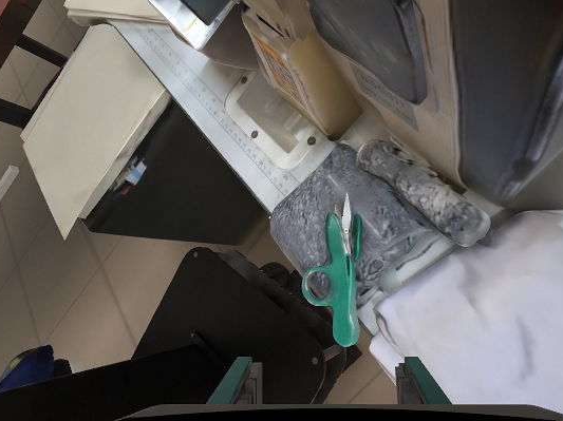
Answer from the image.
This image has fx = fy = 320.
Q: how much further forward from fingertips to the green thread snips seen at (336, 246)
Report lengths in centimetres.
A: ~16.2 cm
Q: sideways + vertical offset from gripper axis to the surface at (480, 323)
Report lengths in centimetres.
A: Right by 10.3 cm, down by 2.4 cm
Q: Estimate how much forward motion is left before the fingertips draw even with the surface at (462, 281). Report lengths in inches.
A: ~4.9 in
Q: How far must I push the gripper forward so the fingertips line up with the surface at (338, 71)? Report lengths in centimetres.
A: ~14.5 cm
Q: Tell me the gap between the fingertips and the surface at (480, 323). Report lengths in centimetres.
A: ~15.8 cm
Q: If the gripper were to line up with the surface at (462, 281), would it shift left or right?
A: Right
